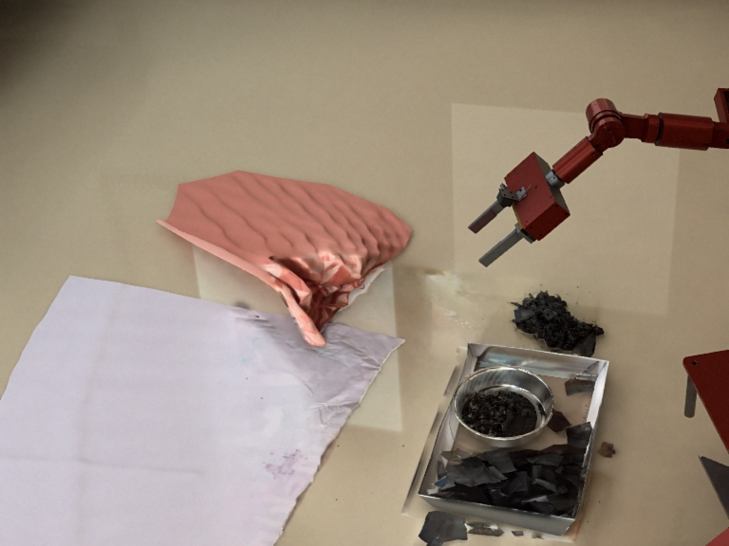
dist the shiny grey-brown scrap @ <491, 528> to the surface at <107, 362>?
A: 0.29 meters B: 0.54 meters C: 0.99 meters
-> C
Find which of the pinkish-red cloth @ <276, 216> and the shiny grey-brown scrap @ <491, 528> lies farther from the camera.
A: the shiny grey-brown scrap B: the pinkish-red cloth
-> B
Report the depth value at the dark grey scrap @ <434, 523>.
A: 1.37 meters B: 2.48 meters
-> B
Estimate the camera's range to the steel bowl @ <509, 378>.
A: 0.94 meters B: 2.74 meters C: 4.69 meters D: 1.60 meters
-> B
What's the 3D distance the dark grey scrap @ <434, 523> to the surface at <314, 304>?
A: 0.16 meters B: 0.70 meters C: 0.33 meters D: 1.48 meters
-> B
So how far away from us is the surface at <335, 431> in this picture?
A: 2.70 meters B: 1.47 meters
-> A
